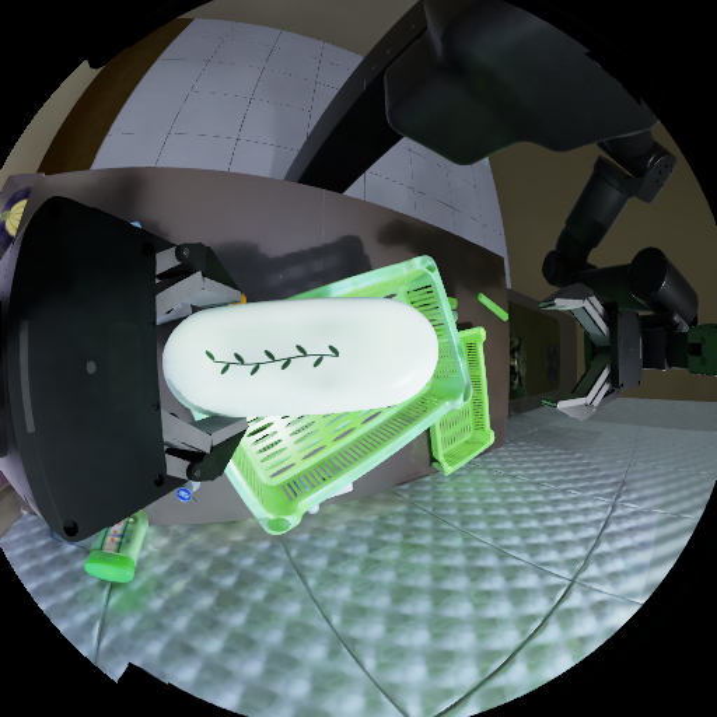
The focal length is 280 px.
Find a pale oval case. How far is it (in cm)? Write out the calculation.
Position in the image: (318, 349)
Endpoints: (297, 298), (303, 414)
Span in the image = √((303 − 297)² + (414 − 298)²) = 116 px
Physical span ≈ 6.1 cm
Distance from the camera = focal length × physical span ÷ span in the image = 280 × 6.1 ÷ 116 = 14.7 cm
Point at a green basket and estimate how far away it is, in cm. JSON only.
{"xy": [474, 450], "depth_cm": 61.1}
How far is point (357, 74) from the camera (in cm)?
38.1
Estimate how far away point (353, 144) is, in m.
0.519
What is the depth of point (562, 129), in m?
0.193
